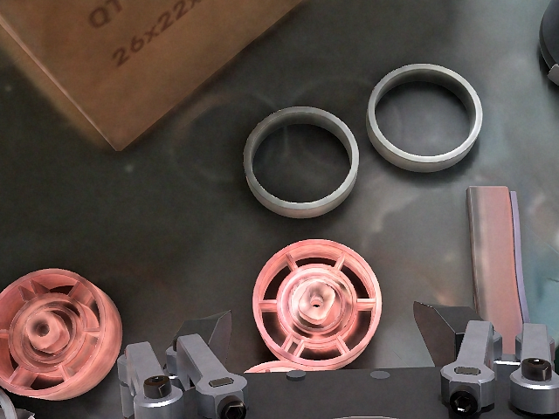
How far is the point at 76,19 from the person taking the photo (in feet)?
0.721

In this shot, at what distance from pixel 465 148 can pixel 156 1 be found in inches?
6.23

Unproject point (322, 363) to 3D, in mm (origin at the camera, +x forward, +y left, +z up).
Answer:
(239, -18, -63)

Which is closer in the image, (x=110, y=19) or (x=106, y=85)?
(x=110, y=19)

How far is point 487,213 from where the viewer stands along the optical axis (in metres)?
0.278

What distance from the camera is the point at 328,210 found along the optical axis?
0.286 m

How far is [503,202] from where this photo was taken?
11.01 inches

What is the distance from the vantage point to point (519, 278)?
0.872ft

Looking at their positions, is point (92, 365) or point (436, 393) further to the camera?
point (92, 365)

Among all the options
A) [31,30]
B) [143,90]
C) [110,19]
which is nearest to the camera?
[31,30]

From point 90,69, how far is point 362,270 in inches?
5.70

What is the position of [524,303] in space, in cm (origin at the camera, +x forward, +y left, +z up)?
(26.2, -11.0, -4.2)

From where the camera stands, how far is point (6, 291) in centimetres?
25.7

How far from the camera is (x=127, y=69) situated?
0.856ft

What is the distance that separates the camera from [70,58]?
0.232 m

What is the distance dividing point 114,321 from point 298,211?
0.322 feet

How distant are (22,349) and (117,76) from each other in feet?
0.423
